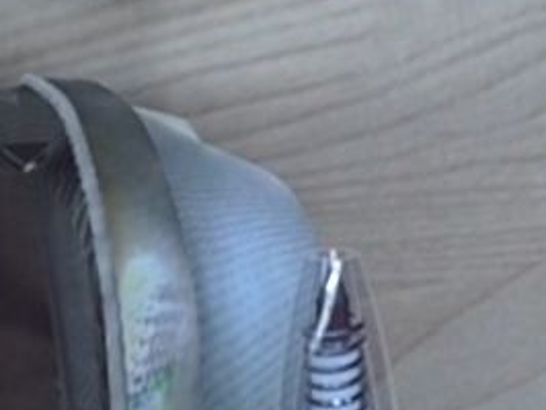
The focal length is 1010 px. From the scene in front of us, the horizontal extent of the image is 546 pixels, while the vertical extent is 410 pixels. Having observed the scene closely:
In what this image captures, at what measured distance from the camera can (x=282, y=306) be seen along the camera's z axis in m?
0.108

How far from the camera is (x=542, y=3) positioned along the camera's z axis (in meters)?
0.192

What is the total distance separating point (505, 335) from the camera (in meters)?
0.209

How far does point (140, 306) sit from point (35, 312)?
111 mm

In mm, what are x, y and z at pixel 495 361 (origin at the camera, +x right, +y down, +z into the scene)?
(46, 33, 210)

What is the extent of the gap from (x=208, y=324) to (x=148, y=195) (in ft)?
0.051

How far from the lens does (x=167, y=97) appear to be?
7.90 inches

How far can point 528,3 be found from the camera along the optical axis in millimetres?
192

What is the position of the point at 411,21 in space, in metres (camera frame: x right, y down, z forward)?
(0.027, -0.036, 0.195)

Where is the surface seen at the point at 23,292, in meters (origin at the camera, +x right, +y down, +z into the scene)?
(-0.049, 0.017, 0.203)

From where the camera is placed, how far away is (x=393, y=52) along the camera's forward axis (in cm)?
19.6

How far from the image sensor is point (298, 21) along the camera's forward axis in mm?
196

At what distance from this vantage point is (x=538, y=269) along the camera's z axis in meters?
0.205

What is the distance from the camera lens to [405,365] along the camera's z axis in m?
0.212
